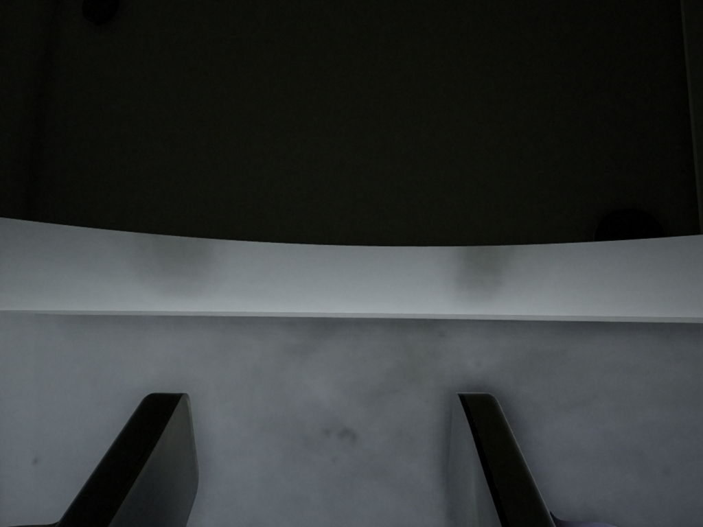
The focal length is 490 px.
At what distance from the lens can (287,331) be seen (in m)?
0.12

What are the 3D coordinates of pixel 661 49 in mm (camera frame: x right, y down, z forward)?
(62, -43, 99)

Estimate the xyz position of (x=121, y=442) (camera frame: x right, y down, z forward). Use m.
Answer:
(-0.034, 0.027, 0.073)

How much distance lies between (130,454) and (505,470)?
0.05m

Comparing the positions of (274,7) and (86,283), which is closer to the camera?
(86,283)

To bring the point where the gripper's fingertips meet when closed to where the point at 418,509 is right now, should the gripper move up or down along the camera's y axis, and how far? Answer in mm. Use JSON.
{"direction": "down", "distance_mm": 19}

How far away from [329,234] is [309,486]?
57mm

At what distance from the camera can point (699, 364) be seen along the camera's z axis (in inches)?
3.59

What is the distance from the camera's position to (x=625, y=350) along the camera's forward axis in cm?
9.5

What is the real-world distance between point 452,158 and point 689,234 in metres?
0.05

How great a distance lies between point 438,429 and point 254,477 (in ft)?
0.15

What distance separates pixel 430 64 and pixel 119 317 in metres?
0.10

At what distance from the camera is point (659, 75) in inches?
3.87

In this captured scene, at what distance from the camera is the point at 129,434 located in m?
0.07

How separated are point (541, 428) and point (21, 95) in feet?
0.54

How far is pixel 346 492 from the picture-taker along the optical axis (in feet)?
0.35

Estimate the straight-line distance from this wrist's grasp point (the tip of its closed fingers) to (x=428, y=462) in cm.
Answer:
2.5

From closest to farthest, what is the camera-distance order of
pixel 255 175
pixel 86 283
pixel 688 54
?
pixel 86 283 < pixel 688 54 < pixel 255 175

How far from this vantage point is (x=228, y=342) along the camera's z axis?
12.1cm

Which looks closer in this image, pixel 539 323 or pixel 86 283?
pixel 86 283

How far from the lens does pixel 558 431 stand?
0.317 feet

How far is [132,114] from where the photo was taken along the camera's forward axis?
5.42 inches

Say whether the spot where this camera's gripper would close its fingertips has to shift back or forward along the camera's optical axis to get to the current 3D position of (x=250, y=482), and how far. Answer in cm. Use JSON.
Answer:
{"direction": "forward", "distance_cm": 2.0}

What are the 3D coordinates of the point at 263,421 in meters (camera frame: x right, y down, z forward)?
(-0.021, 0.037, 0.115)

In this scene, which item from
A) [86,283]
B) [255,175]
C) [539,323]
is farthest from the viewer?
[255,175]

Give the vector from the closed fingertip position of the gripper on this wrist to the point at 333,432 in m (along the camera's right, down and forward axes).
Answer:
(0.001, 0.006, 0.016)
